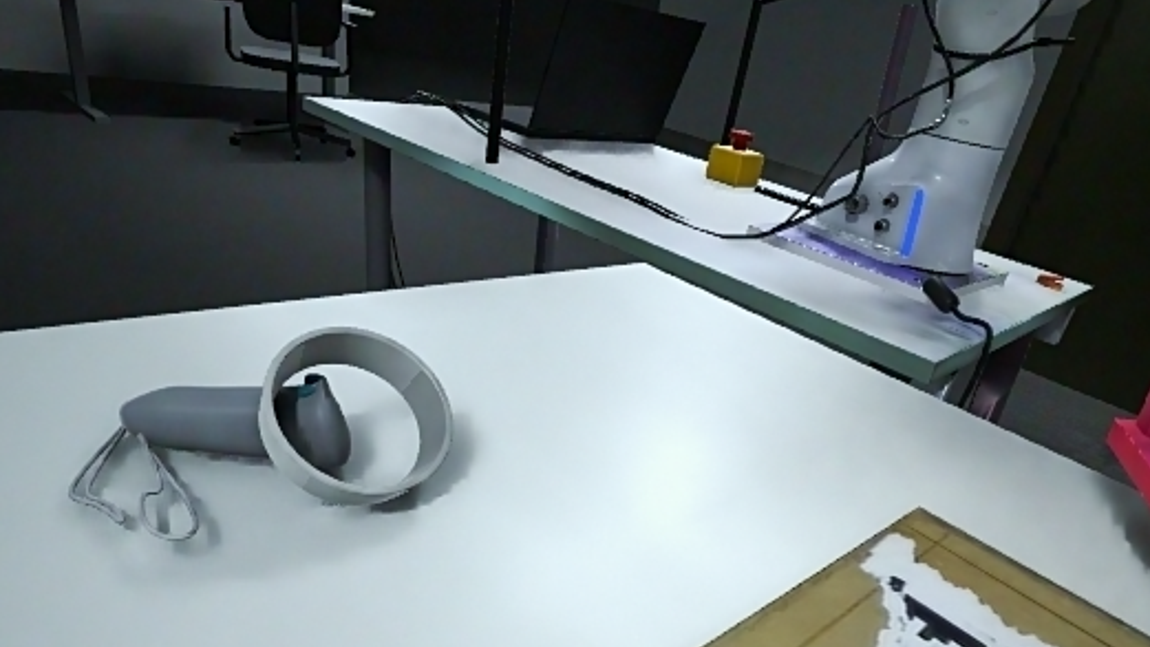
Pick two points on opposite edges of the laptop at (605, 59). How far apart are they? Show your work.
Physical span ≈ 24.3 cm
Edge pixels: (587, 141), (619, 2)
Span in the image = sqrt((619 - 587)^2 + (141 - 2)^2) = 143 px
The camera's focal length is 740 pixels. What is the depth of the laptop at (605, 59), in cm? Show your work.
Depth = focal length * physical span / span in the image = 740 * 24.3 / 143 = 125.7 cm
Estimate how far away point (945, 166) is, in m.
0.836
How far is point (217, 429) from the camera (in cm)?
35.3
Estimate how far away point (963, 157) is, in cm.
82.8
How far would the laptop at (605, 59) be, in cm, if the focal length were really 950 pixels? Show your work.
Depth = focal length * physical span / span in the image = 950 * 24.3 / 143 = 161.4 cm
